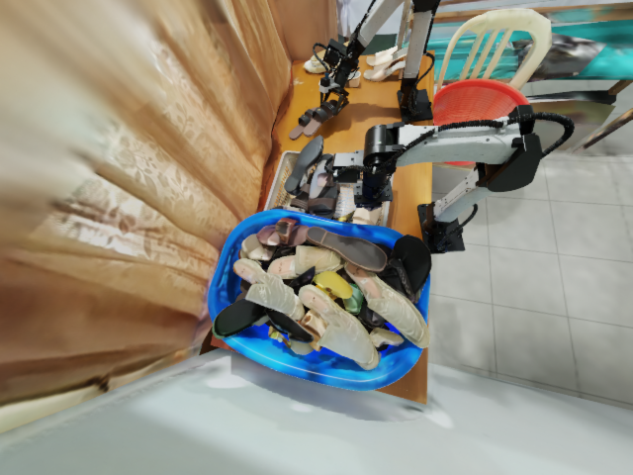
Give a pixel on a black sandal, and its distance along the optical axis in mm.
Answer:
[402, 278], 482 mm

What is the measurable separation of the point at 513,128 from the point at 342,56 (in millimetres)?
722

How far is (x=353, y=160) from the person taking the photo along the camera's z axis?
1.412 feet

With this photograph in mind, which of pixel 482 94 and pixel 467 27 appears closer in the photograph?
pixel 467 27

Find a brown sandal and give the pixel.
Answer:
(320, 114)

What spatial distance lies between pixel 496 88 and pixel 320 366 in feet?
5.201

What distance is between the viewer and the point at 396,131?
37.1 centimetres

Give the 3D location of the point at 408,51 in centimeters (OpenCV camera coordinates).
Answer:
(34.0, -68.1, 71.0)

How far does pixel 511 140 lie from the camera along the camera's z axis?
1.005ft

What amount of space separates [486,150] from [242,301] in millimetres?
652

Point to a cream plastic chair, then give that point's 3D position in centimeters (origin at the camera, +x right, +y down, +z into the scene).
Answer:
(478, 24), at (75.7, -99.8, 90.4)

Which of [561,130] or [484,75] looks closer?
[484,75]

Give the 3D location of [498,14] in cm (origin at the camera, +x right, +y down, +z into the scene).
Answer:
(81.9, -100.2, 86.7)

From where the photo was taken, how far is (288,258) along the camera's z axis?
23.29 inches

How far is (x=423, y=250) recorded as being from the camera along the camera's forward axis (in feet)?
1.620

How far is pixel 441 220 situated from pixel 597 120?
5.919 feet

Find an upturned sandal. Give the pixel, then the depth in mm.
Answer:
(355, 247), 543 mm

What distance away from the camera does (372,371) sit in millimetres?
475

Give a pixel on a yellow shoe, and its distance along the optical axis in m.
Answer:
(332, 281), 0.514 m

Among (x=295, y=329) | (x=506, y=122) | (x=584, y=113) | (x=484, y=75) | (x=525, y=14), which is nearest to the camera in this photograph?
(x=506, y=122)

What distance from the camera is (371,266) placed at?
504 millimetres

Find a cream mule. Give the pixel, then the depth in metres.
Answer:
(386, 304), 0.448 metres

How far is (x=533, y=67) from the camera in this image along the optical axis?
920mm
